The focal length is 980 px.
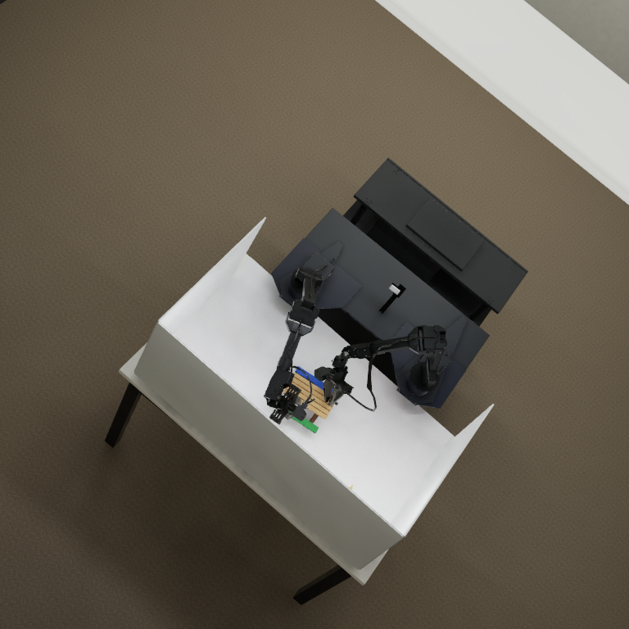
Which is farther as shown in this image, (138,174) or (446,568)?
(138,174)

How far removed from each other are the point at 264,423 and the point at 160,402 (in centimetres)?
54.8

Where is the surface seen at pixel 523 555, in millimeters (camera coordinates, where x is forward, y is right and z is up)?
(4660, 993, -1144)

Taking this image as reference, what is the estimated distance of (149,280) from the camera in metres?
4.654

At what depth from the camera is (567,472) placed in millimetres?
4940

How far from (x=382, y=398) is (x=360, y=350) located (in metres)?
0.444

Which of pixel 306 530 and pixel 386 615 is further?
pixel 386 615

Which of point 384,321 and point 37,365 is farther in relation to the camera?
point 37,365

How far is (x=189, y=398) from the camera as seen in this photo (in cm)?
348.6

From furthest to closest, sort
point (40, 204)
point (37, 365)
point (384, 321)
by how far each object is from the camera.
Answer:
point (40, 204) > point (37, 365) > point (384, 321)

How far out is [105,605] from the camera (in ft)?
12.998

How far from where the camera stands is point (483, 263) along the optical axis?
4389 mm

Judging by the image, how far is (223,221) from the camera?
4927 mm

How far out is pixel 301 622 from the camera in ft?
13.732

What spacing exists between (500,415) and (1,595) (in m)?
2.501

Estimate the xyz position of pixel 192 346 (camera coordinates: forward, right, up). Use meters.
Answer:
(3.757, -0.465, -0.124)

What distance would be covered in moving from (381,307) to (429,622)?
1.465m

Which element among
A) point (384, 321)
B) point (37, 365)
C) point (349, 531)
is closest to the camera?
point (349, 531)

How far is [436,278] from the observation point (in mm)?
4612

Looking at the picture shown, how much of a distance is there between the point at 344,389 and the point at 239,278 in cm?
73.1

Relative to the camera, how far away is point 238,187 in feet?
16.551

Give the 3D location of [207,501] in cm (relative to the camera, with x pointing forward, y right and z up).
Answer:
(428.2, -46.6, -81.6)

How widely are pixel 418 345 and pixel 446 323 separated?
598mm
